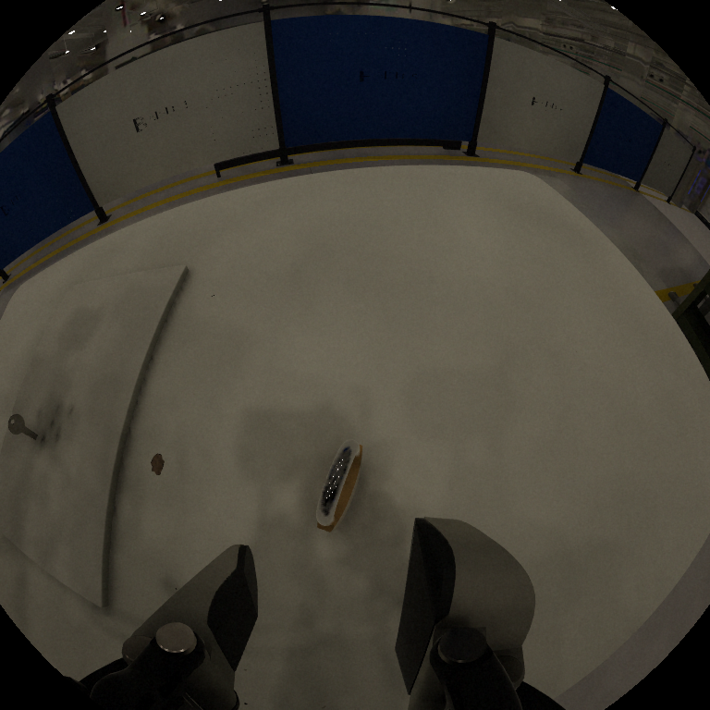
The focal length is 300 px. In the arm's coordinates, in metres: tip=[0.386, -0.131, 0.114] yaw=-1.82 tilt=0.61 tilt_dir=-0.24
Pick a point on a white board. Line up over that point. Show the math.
White board: pixel (82, 381)
Going straight down, the gripper lands at: (341, 547)
Error right in the image ≈ -0.227 m
Error up in the image ≈ 0.091 m
Image right, in the arm's axes = (cos(yaw), sin(yaw)) = (cos(-1.82), sin(-1.82)) = (-0.247, -0.969)
Image up, in the arm's axes = (-sin(yaw), cos(yaw)) = (0.969, -0.247)
Move = error right × image right + error up × image up = -0.227 × (-0.247, -0.969) + 0.091 × (0.969, -0.247) = (0.144, 0.197) m
Target = tip + move = (0.386, -0.131) + (0.144, 0.197) = (0.530, 0.066) m
Distance to move = √(0.144² + 0.197²) = 0.244 m
Lined up before the move (within 0.02 m)? 0.244 ≥ 0.02, so no
